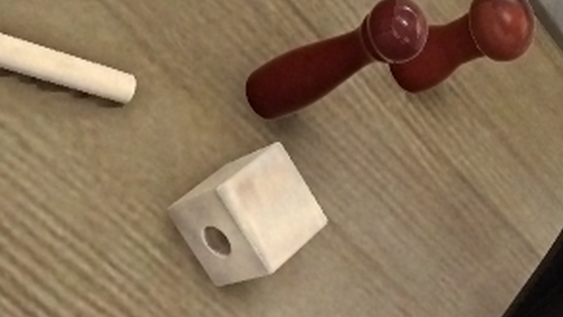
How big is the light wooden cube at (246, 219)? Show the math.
Real span ~ 4.0 cm
Opposite edges: (194, 254), (304, 182)
Span in pixels = sqrt((304 - 194)**2 + (254 - 182)**2) = 131 px
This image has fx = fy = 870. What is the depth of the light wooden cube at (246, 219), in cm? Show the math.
Distance = focal length * real span / span in pixels = 870 * 4.0 / 131 = 26.6 cm
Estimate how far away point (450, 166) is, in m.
0.36
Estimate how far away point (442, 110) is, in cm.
35.8
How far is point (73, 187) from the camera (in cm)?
24.5
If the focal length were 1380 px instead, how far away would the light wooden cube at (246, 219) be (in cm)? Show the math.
Distance = focal length * real span / span in pixels = 1380 * 4.0 / 131 = 42.1 cm
